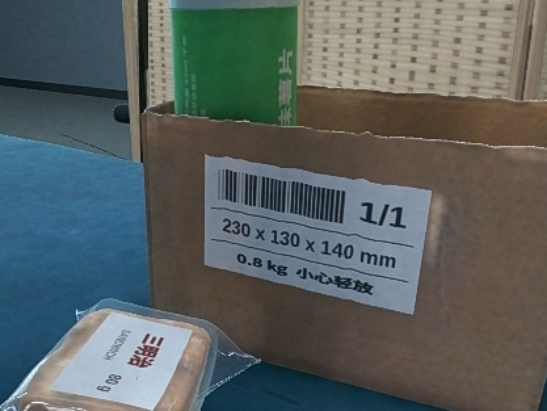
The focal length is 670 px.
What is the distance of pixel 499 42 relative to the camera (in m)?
1.134

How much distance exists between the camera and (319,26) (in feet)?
4.569

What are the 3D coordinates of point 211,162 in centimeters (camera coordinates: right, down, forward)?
(-3.4, -2.4, 37.1)

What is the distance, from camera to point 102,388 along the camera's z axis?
0.862 feet

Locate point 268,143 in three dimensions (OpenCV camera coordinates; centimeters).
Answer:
(-0.3, -3.2, 35.4)

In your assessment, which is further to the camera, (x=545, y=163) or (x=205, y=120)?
(x=205, y=120)

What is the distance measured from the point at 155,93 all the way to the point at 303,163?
4.737 ft

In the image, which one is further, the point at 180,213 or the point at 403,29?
the point at 403,29

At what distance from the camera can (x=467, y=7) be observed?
116.1 cm

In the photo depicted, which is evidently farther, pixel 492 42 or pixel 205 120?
pixel 492 42

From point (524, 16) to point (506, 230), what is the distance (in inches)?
34.56

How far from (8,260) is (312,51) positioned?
1005 millimetres

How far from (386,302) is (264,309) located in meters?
0.073

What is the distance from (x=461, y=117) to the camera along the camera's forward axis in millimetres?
447

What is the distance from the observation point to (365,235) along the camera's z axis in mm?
344

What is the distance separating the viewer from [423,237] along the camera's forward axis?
1.091 ft

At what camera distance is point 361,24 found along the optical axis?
4.327ft
